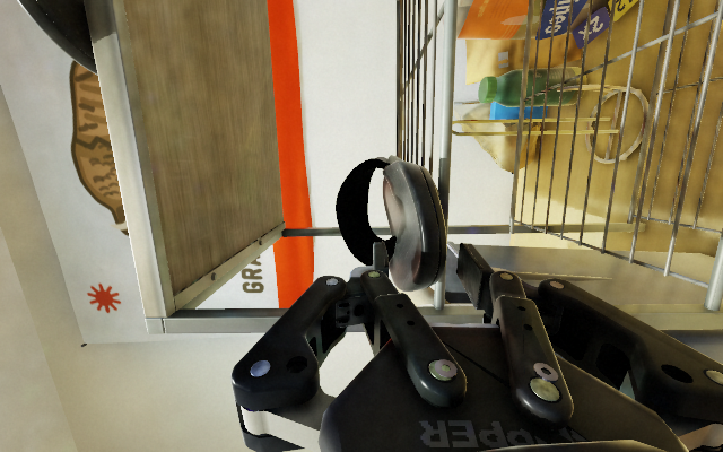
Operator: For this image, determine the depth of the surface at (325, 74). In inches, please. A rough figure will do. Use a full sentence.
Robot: The estimated depth of the surface at (325, 74) from the camera is 32 inches.
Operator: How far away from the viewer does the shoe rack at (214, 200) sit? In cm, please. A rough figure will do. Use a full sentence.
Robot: Seen from the camera, the shoe rack at (214, 200) lies at a depth of 27 centimetres.
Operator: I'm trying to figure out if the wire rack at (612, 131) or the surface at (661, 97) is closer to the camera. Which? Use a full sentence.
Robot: Weighing the wire rack at (612, 131) against the surface at (661, 97) for camera distance, the nearer is the surface at (661, 97).
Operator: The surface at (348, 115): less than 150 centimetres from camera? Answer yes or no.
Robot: yes
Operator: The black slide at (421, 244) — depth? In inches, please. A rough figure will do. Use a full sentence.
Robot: From the lens, the black slide at (421, 244) is about 6 inches away.
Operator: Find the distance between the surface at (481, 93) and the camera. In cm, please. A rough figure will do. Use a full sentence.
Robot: Along the camera's viewing axis, the surface at (481, 93) is 65 centimetres out.
